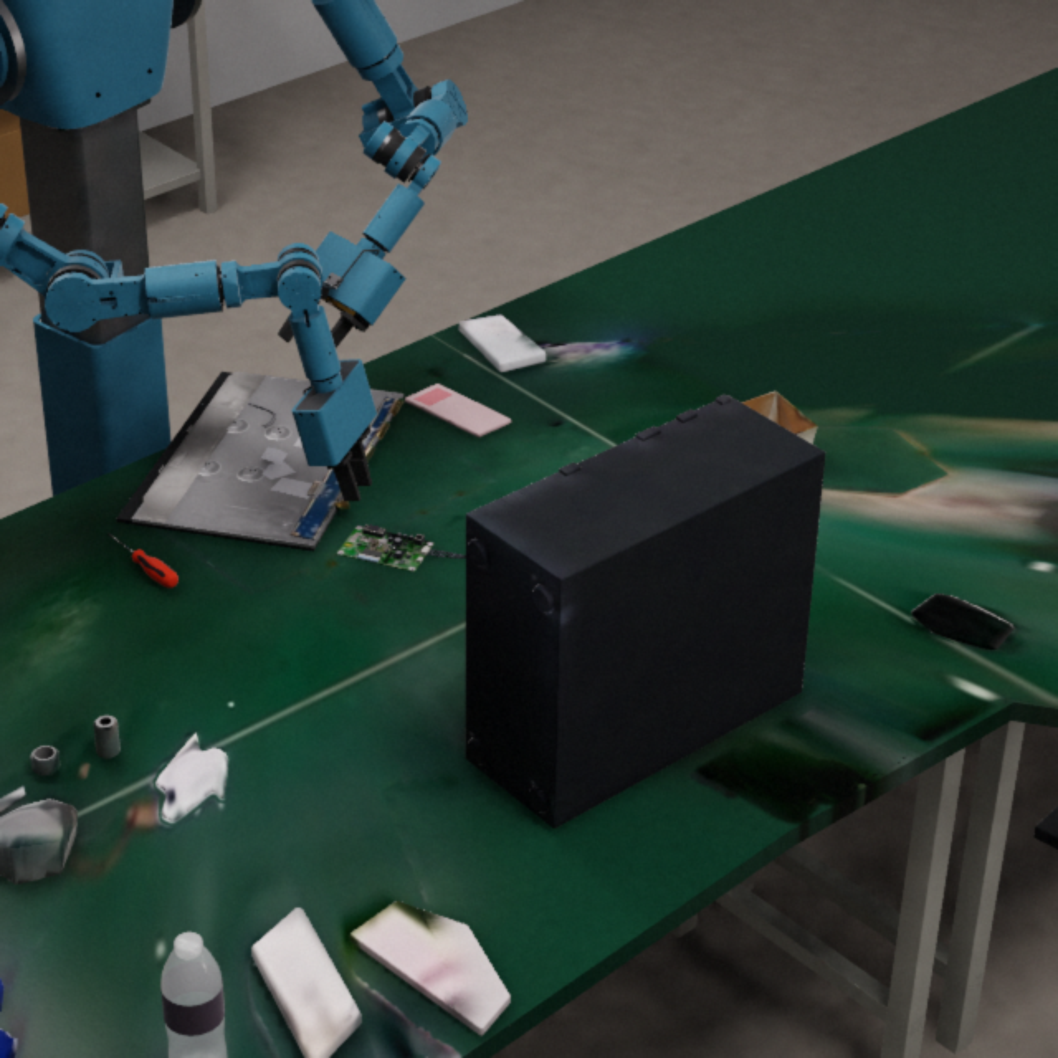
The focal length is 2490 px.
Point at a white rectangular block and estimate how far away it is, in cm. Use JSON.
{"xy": [303, 1002], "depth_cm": 265.0}
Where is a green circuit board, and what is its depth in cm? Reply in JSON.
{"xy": [361, 543], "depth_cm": 339.3}
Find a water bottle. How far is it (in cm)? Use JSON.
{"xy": [182, 971], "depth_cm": 246.4}
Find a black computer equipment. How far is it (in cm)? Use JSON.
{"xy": [643, 589], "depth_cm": 282.0}
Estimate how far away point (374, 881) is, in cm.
284.0
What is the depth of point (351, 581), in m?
3.32
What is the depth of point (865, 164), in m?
4.38
